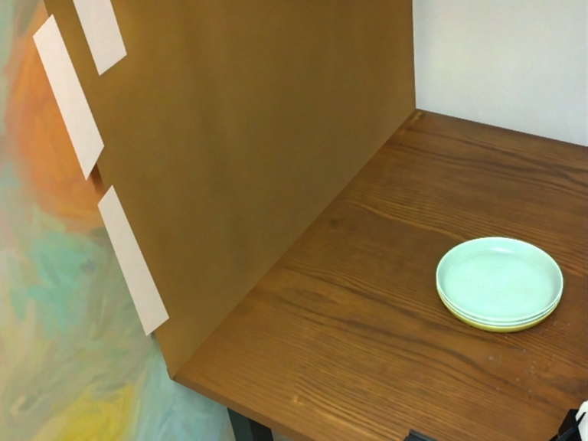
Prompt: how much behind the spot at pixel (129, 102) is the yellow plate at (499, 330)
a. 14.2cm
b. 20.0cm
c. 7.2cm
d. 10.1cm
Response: b.

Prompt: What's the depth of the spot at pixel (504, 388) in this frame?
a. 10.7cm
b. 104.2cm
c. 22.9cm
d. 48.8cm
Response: b.

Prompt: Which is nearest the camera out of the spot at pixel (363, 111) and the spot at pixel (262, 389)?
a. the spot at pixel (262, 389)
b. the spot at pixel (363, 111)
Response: a.

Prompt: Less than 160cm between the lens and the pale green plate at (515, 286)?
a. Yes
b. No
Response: a.

